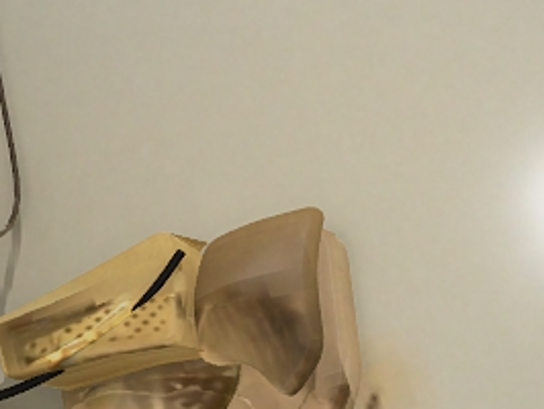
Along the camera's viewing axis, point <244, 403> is 61.1 centimeters out.
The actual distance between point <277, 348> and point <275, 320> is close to 1.8 centimeters.
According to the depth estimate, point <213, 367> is 61.9 centimeters from the camera.
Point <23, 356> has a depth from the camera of 59.4 centimeters.
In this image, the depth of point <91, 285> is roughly 61.4 centimeters.
